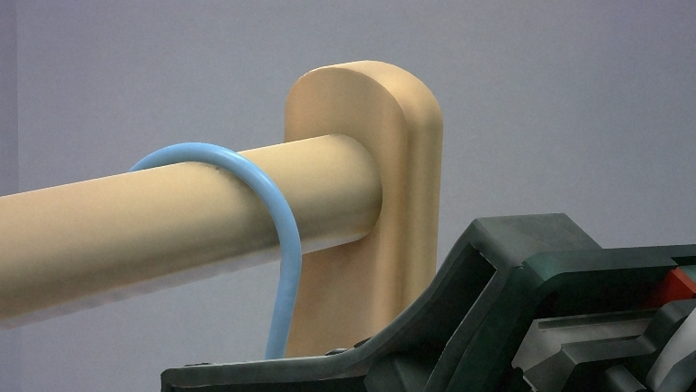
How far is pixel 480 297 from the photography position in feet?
0.886

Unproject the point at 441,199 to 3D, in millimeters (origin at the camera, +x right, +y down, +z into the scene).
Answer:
(39, 1, 748)

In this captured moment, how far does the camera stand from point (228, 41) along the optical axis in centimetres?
79.2

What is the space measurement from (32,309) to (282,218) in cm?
7.3

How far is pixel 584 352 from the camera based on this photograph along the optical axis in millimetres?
261

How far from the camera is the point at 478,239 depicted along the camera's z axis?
0.270 meters

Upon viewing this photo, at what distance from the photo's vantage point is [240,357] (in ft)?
2.687

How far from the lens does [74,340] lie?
87.1 centimetres

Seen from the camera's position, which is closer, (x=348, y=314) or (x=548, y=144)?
(x=348, y=314)

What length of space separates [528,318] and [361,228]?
0.740ft

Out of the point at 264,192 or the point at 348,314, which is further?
the point at 348,314

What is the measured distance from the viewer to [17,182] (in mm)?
872

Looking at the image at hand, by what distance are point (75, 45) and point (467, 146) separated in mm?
210

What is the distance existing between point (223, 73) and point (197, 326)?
0.120 meters

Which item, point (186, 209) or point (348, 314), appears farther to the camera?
point (348, 314)

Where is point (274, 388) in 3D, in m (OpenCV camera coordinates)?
(-0.014, 0.037, 0.340)

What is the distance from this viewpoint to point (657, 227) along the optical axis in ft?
2.293
